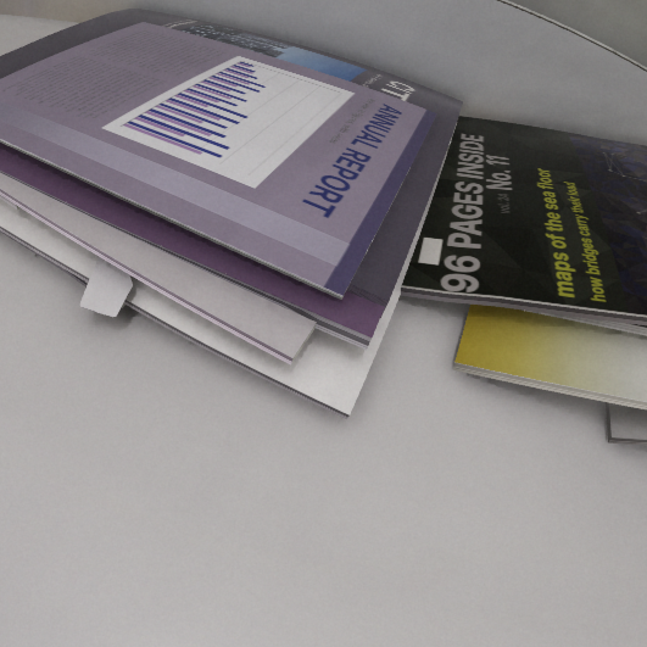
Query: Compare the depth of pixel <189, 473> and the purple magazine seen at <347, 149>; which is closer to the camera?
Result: pixel <189, 473>
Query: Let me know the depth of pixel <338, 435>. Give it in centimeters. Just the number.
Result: 15.4
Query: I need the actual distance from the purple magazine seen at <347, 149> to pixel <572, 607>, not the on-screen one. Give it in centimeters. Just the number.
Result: 21.2
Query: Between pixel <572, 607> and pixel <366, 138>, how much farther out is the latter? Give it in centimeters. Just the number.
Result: 9.8
